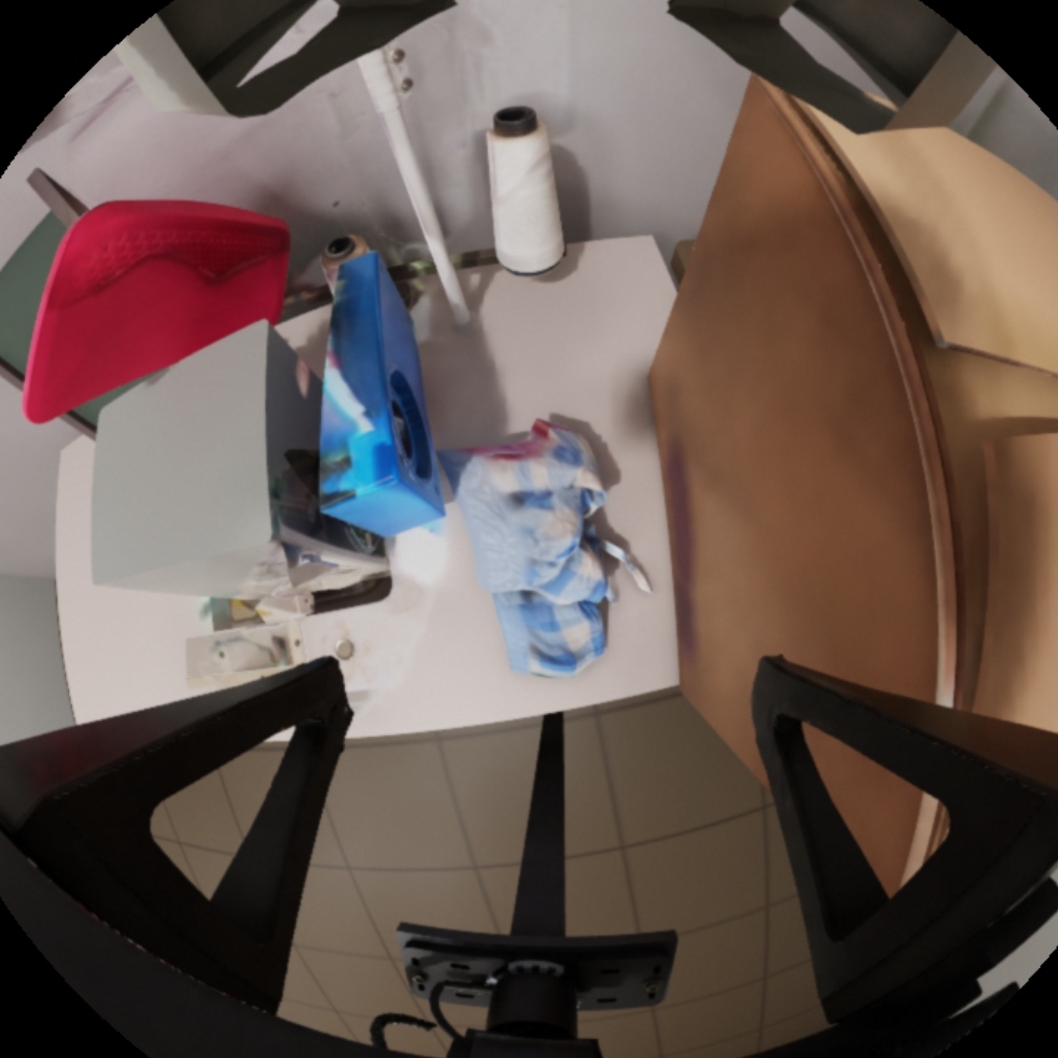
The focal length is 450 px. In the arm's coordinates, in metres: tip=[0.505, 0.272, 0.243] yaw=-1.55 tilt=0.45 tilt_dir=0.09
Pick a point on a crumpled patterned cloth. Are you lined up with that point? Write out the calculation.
Crumpled patterned cloth: pixel (515, 512)
Going straight down, the gripper lands at: (559, 613)
Error right in the image: about -0.035 m
Error up in the image: about 0.082 m
Image right, in the arm's axes = (cos(yaw), sin(yaw)) = (cos(-1.55), sin(-1.55)) = (0.021, -1.000)
Image up, in the arm's axes = (-sin(yaw), cos(yaw)) = (1.000, 0.021)
Move = error right * image right + error up * image up = -0.035 * (0.021, -1.000) + 0.082 * (1.000, 0.021) = (0.081, 0.037) m
Goal = tip + move = (0.505, 0.272) + (0.081, 0.037) = (0.586, 0.309) m
Length of the move = sqrt(0.081^2 + 0.037^2) = 0.089 m
Lined up (within 0.02 m)? 0.089 >= 0.02, so no
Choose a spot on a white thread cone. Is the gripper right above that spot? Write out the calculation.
White thread cone: pixel (515, 179)
Going straight down, the gripper lands at: (559, 613)
Error right in the image: about -0.033 m
Error up in the image: about 0.358 m
Image right, in the arm's axes = (cos(yaw), sin(yaw)) = (cos(-1.55), sin(-1.55)) = (0.021, -1.000)
Image up, in the arm's axes = (-sin(yaw), cos(yaw)) = (1.000, 0.021)
Move = error right * image right + error up * image up = -0.033 * (0.021, -1.000) + 0.358 * (1.000, 0.021) = (0.357, 0.041) m
Goal = tip + move = (0.505, 0.272) + (0.357, 0.041) = (0.862, 0.313) m
Length of the move = sqrt(0.357^2 + 0.041^2) = 0.359 m
Lined up (within 0.02 m)? 0.359 >= 0.02, so no
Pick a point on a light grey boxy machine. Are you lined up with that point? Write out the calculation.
Light grey boxy machine: pixel (326, 473)
Going straight down, the gripper lands at: (559, 613)
Error right in the image: about -0.154 m
Error up in the image: about 0.095 m
Image right, in the arm's axes = (cos(yaw), sin(yaw)) = (cos(-1.55), sin(-1.55)) = (0.021, -1.000)
Image up, in the arm's axes = (-sin(yaw), cos(yaw)) = (1.000, 0.021)
Move = error right * image right + error up * image up = -0.154 * (0.021, -1.000) + 0.095 * (1.000, 0.021) = (0.092, 0.156) m
Goal = tip + move = (0.505, 0.272) + (0.092, 0.156) = (0.597, 0.428) m
Length of the move = sqrt(0.092^2 + 0.156^2) = 0.181 m
Lined up (within 0.02 m)? 0.181 >= 0.02, so no
